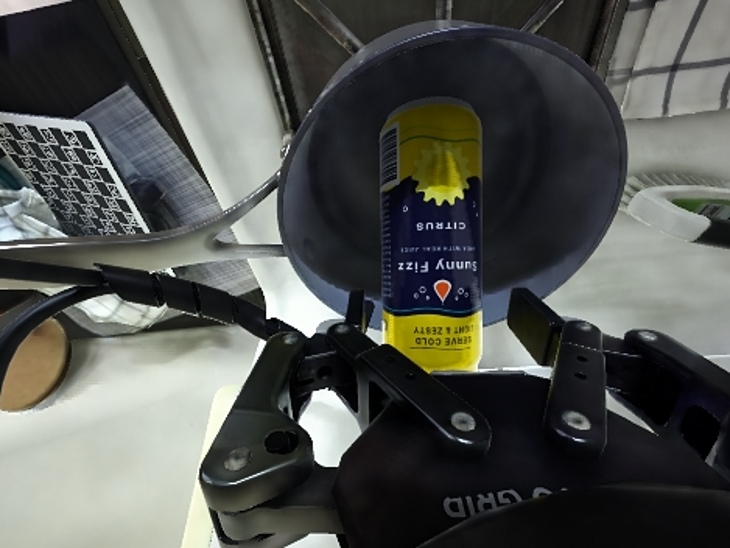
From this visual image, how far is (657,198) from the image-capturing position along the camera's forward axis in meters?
0.237

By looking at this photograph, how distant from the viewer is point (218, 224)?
0.502 ft

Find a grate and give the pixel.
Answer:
[256,21]

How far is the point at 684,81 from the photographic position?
0.703ft

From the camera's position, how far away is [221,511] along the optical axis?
0.064m

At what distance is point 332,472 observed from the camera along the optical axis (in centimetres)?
7.1

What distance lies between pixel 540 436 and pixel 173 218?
543mm

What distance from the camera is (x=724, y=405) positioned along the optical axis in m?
0.080

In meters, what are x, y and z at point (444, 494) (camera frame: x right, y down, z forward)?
(0.016, 0.043, 0.060)

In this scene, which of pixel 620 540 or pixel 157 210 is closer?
pixel 620 540

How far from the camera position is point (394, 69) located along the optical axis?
0.183 metres

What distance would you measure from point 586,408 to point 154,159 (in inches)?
20.46

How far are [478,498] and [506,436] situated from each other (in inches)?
0.71

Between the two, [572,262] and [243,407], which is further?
[572,262]

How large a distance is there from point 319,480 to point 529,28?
230 millimetres

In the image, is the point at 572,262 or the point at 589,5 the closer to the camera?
the point at 572,262

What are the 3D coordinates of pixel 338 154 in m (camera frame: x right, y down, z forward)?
(-0.018, -0.080, 0.215)

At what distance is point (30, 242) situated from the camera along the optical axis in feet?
0.466
